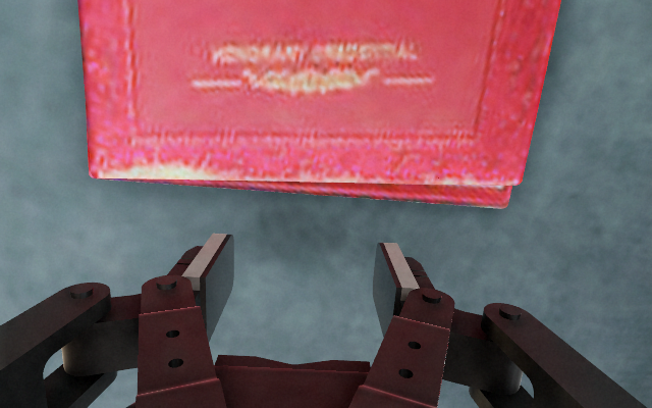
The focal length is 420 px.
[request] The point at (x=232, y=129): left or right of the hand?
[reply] left
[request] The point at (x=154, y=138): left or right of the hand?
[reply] left
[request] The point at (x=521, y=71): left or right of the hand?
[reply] right
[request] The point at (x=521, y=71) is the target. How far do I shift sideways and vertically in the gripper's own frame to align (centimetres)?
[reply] 7.5 centimetres to the right; 6.7 centimetres up
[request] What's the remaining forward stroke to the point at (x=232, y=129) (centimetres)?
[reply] 1.2 centimetres
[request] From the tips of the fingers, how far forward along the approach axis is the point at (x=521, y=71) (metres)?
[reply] 0.012 metres
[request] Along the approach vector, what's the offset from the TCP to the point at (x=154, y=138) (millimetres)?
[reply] 12 millimetres
